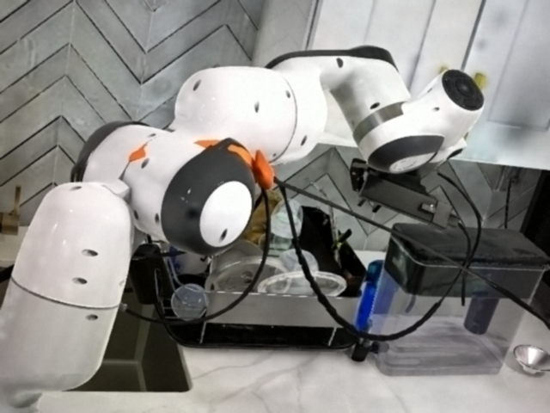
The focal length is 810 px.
Operator: Tell me which of point <424, 199> and point <526, 409> sits nearer to the lens.
Robot: point <424, 199>
Operator: Distance of point <203, 354> from the lens?
Robot: 1.43 meters
Operator: Which one is more distant from the lens: point <344, 304> or point <235, 223>?
Robot: point <344, 304>
